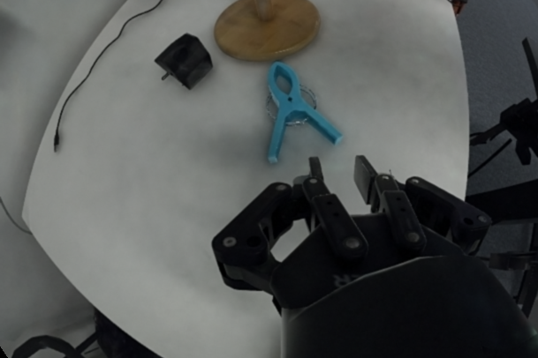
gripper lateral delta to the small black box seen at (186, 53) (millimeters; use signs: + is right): -162
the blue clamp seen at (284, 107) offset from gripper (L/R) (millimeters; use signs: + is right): -40
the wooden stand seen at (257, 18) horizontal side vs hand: left
